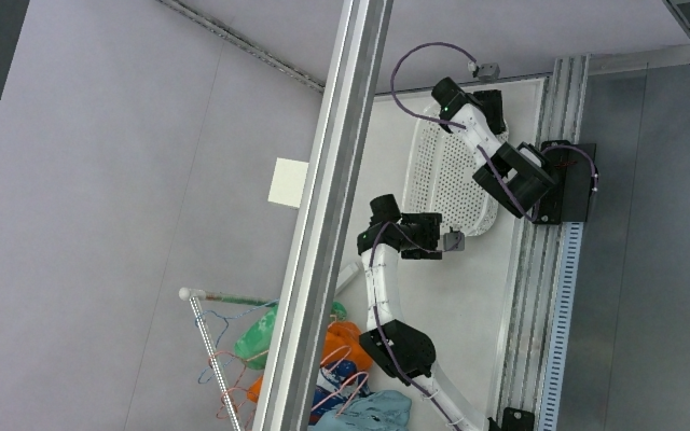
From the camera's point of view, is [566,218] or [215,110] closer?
[566,218]

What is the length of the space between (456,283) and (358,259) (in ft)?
1.068

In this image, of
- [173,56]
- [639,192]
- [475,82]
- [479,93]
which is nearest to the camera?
[639,192]

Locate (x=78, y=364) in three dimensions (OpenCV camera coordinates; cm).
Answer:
(-60.6, 33.9, 174.5)

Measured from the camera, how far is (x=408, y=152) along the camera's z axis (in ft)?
6.755

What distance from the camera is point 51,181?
1686 mm

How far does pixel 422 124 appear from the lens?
6.375ft

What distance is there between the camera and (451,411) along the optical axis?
150.5 centimetres

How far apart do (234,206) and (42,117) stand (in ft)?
1.882

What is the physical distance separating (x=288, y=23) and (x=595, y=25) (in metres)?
0.740

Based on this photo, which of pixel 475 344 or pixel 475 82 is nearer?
pixel 475 344

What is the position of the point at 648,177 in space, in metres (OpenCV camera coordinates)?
(0.634, -0.080, 1.607)

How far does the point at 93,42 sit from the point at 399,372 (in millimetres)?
1013

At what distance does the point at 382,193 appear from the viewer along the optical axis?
6.822 ft

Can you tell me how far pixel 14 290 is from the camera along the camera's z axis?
1.634 metres

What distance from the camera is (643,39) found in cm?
166.6

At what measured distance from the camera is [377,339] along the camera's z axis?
145.4 cm
